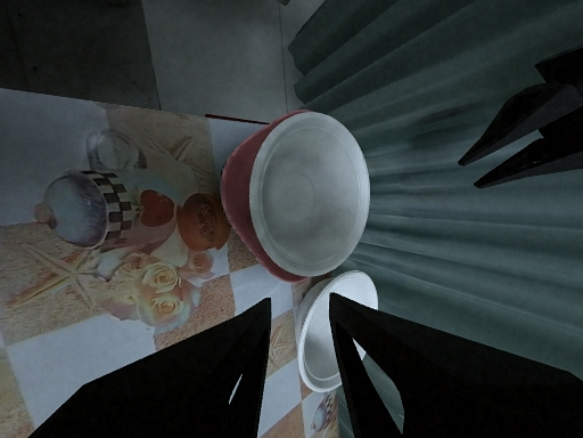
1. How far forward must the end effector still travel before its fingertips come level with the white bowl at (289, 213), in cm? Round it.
10cm
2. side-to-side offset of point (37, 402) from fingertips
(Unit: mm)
Left by 160mm
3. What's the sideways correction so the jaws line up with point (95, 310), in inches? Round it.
Left by 5in
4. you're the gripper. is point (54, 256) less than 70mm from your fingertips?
No
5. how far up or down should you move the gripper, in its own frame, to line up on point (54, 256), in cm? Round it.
Up by 2cm
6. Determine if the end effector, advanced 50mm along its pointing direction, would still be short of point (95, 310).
No
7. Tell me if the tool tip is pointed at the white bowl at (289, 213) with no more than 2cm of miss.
No
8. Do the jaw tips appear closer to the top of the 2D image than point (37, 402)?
Yes
